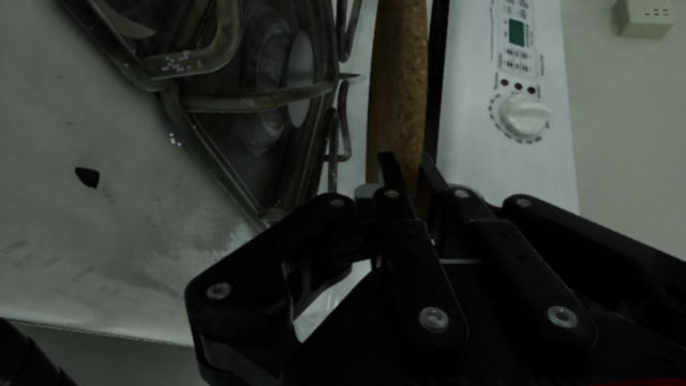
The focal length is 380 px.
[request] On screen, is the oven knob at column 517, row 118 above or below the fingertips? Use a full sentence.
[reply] In the image, the oven knob at column 517, row 118 is above the fingertips.
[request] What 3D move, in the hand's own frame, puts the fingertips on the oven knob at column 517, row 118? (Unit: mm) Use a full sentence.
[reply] Go 176 mm to the right, 50 mm down and 242 mm forward.
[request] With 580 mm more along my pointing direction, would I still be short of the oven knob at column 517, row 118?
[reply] no
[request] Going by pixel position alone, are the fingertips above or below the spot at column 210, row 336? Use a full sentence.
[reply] In the photo, the fingertips are above the spot at column 210, row 336.
